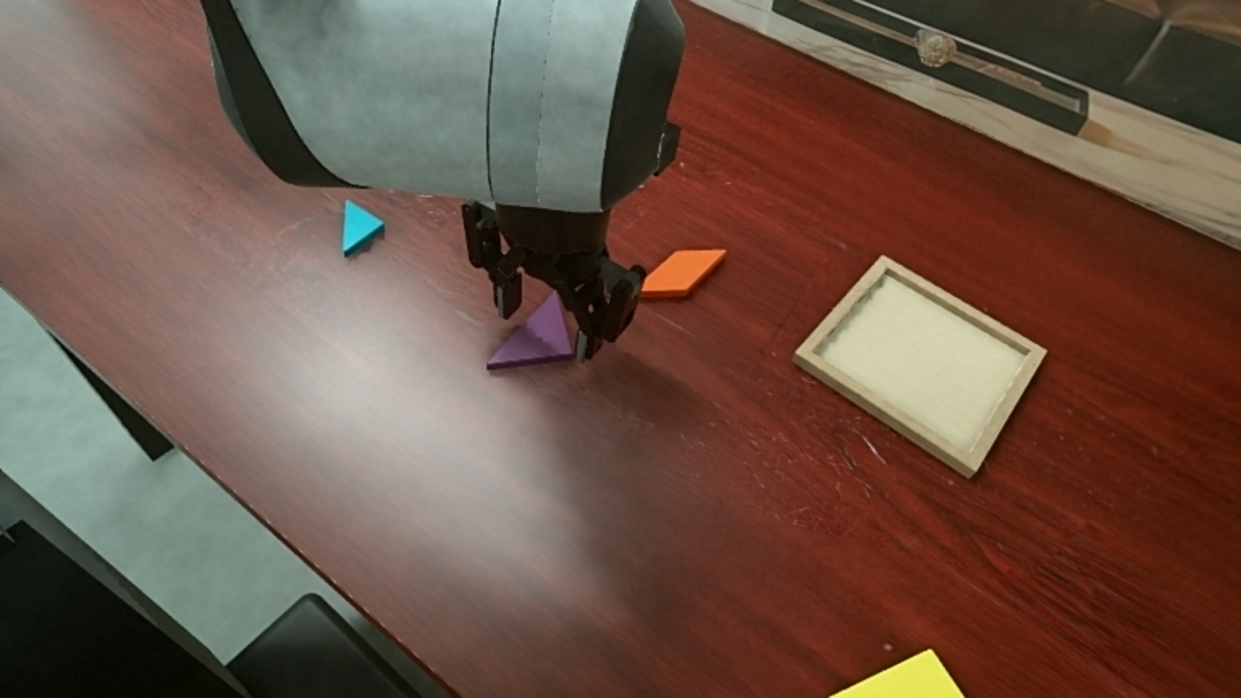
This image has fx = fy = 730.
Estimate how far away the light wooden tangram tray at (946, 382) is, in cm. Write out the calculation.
Real span ≈ 15.7 cm
Edges: (840, 303), (1008, 415)
Apparent span = √((1008 - 840)² + (415 - 303)²) = 202 px
Distance = focal length × real span / apparent span = 730 × 15.7 / 202 = 56.7 cm
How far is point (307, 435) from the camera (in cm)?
50.9
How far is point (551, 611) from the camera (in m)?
0.45
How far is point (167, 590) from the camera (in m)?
1.14
